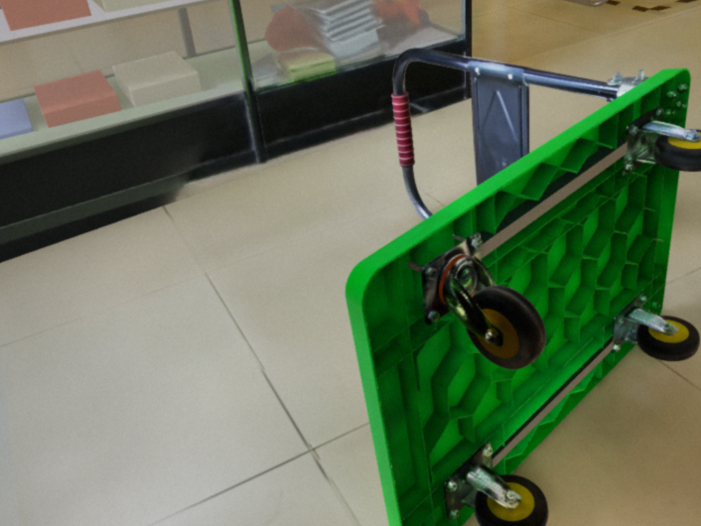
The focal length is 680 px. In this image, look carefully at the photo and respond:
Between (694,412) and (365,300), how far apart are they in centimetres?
67.9

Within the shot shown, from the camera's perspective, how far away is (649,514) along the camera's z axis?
37.13 inches

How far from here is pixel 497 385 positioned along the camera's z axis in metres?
0.957

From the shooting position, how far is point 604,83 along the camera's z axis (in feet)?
3.519

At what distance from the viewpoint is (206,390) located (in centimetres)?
124.0

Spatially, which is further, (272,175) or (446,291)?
(272,175)

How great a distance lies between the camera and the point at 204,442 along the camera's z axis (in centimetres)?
113.9

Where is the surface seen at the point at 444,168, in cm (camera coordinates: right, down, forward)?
(25.5, -25.8, 185.2)

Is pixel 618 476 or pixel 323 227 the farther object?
pixel 323 227

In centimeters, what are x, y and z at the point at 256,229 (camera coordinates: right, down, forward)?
(-23.4, -8.3, 169.1)

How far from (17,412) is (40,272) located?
484mm

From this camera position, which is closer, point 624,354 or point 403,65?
point 624,354

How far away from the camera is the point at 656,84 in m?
0.957

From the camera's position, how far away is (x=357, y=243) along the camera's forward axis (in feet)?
5.215

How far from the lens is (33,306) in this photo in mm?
1522

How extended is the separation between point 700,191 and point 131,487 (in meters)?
1.401

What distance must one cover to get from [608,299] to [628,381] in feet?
0.566
